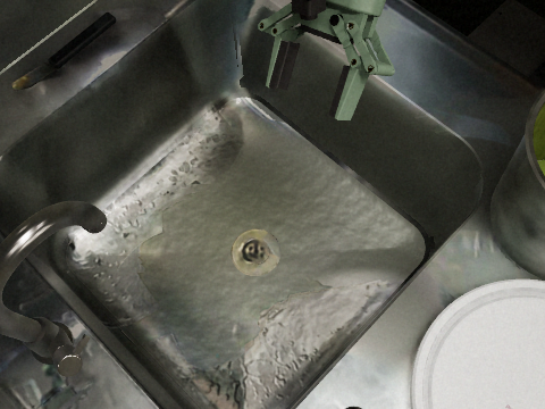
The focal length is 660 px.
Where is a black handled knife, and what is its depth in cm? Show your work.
Position in the image: (67, 50)
Edges: (15, 90), (114, 16)
Span in pixels = √((114 - 15)² + (90 - 16)²) = 124 px
Actual span ≈ 18.0 cm
Depth = focal length × actual span / span in pixels = 660 × 18.0 / 124 = 95.8 cm
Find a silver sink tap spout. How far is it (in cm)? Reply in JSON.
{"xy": [30, 232], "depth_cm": 61.1}
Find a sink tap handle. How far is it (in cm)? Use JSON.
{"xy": [69, 362], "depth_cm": 70.9}
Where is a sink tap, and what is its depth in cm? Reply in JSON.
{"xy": [47, 343], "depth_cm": 73.2}
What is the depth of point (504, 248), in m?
0.80
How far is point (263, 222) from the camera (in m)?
1.13
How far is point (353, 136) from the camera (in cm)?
108.1
